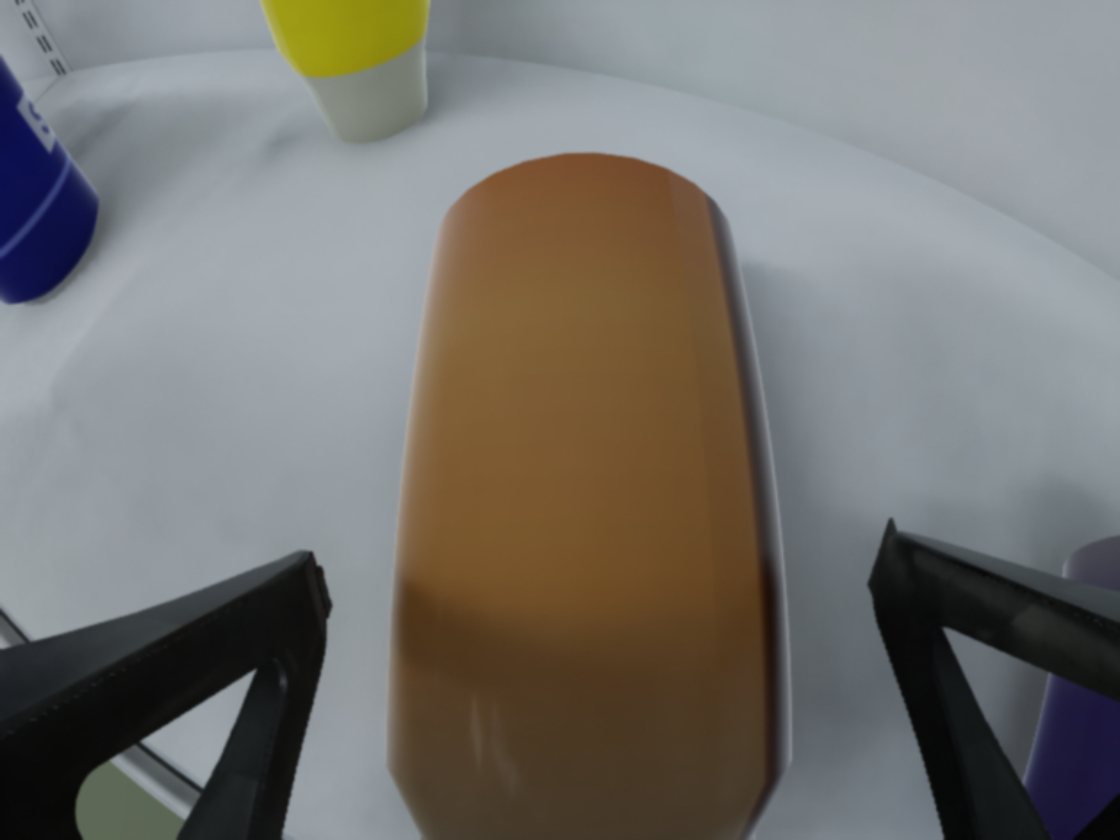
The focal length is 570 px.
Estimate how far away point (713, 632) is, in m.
0.06
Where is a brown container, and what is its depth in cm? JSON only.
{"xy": [586, 640], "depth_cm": 6.0}
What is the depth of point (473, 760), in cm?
5.7
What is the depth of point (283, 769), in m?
0.06
